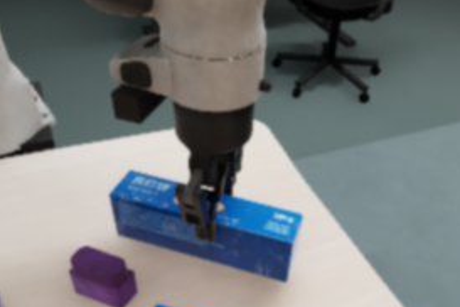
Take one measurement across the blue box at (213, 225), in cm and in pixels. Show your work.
Real size ≈ 22.0 cm
Edges: (109, 196), (297, 249)
Size in the image = sqrt((297 - 109)^2 + (249 - 196)^2) = 195 px
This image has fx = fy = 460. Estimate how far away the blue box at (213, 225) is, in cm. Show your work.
Distance from the camera = focal length * real size / size in the image = 460 * 22.0 / 195 = 51.9 cm
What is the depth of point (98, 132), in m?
2.106
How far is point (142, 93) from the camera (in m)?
0.399
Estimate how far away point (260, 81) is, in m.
0.395
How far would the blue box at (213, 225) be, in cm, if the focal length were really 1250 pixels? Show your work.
Distance from the camera = focal length * real size / size in the image = 1250 * 22.0 / 195 = 141.0 cm
